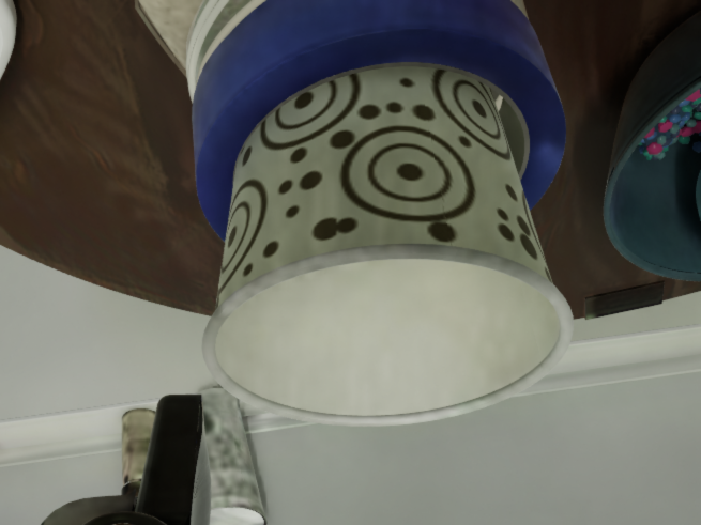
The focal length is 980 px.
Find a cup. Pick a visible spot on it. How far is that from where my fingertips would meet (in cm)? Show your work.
Where the fingertips would meet: at (462, 406), depth ≈ 16.9 cm
Cup: at (398, 280), depth ≈ 28.5 cm
Ahead = object depth − fingertip depth = 28.5 − 16.9 = 11.6 cm
Right of the fingertips ≈ 0.2 cm
Down from the fingertips ≈ -2.5 cm
Straight-line distance = √(ahead² + right² + down²) = √(11.6² + 0.2² + (-2.5)²) = 11.9 cm
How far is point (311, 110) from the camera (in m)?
0.23
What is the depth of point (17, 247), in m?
0.55
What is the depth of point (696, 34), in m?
0.43
